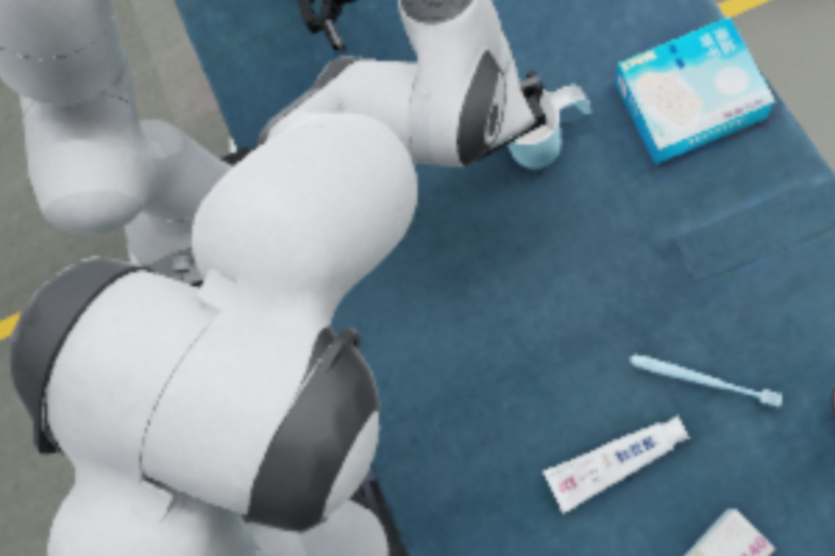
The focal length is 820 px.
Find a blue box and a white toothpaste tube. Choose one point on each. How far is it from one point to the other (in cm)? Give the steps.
Blue box: pixel (669, 109), depth ≈ 107.7 cm
White toothpaste tube: pixel (605, 473), depth ≈ 99.4 cm
Gap across the image ≈ 46.8 cm
Depth gap = 107.7 - 99.4 = 8.3 cm
Distance = sqrt(gap across the image^2 + depth gap^2) = sqrt(46.8^2 + 8.3^2) = 47.5 cm
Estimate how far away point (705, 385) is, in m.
1.026
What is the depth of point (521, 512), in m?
1.020
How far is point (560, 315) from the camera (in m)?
1.077
